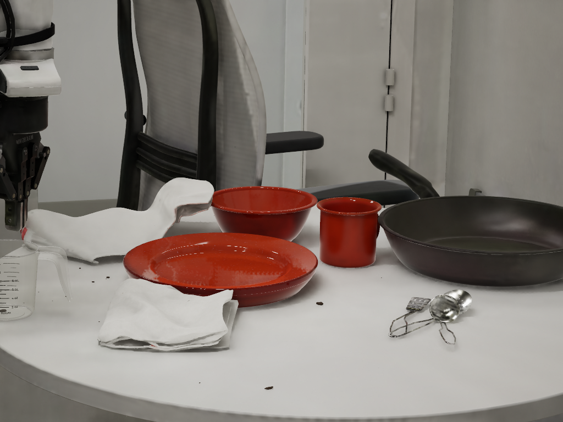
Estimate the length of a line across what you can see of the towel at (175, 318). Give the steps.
True span ≈ 15.6 cm
Endpoints: (107, 310), (232, 325)
Span in pixels = sqrt((232 - 107)^2 + (325 - 310)^2) = 126 px
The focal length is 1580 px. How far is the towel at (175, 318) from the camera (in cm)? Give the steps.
Depth = focal length * true span / span in pixels = 1580 * 15.6 / 126 = 195.6 cm
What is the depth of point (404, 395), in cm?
175.2
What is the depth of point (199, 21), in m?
2.747
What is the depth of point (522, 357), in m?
1.882
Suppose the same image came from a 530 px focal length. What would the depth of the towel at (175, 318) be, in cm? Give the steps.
Depth = focal length * true span / span in pixels = 530 * 15.6 / 126 = 65.6 cm
